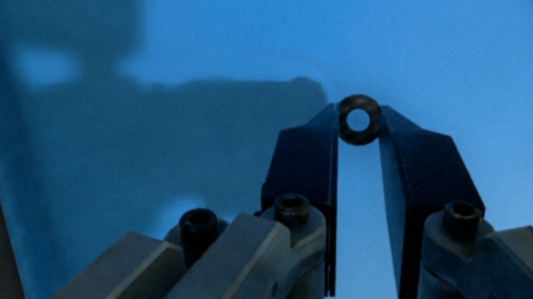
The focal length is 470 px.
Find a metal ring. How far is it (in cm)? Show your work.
Position in the image: (355, 136)
Opposite edges: (357, 146), (359, 94)
Span in the image = sqrt((359 - 357)^2 + (146 - 94)^2) = 52 px
Actual span ≈ 1.5 cm
Distance = focal length * actual span / span in the image = 470 * 1.5 / 52 = 13.6 cm
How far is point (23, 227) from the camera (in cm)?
15.6
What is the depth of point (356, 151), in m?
0.162
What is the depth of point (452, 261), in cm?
6.4
